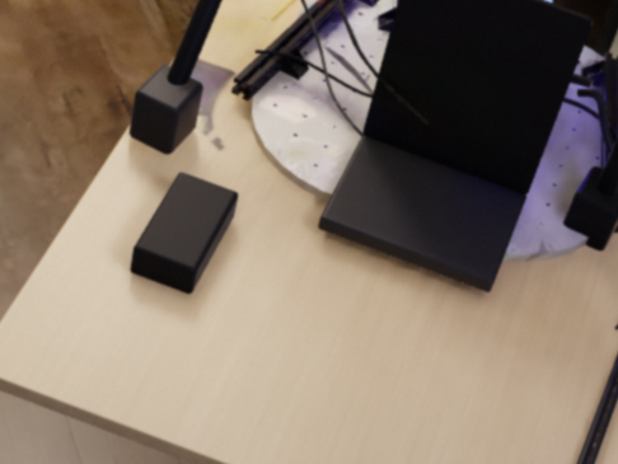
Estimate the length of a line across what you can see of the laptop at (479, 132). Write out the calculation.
Physical span ≈ 21.6 cm
Opposite edges: (372, 94), (542, 155)
Span in the image = √((542 - 372)² + (155 - 94)²) = 181 px
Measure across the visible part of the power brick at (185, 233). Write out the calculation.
Physical span ≈ 8.2 cm
Opposite edges: (152, 215), (216, 250)
Span in the image = √((216 - 152)² + (250 - 215)²) = 73 px
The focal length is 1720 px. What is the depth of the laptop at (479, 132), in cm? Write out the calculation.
Depth = focal length · physical span / span in the image = 1720 · 21.6 / 181 = 205.3 cm
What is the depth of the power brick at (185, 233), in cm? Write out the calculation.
Depth = focal length · physical span / span in the image = 1720 · 8.2 / 73 = 193.2 cm
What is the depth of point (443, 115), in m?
2.050
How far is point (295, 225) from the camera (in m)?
2.026
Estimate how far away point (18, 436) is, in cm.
275.8
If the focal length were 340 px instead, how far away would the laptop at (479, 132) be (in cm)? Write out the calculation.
Depth = focal length · physical span / span in the image = 340 · 21.6 / 181 = 40.6 cm
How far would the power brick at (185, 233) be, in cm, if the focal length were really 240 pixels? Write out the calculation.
Depth = focal length · physical span / span in the image = 240 · 8.2 / 73 = 27.0 cm
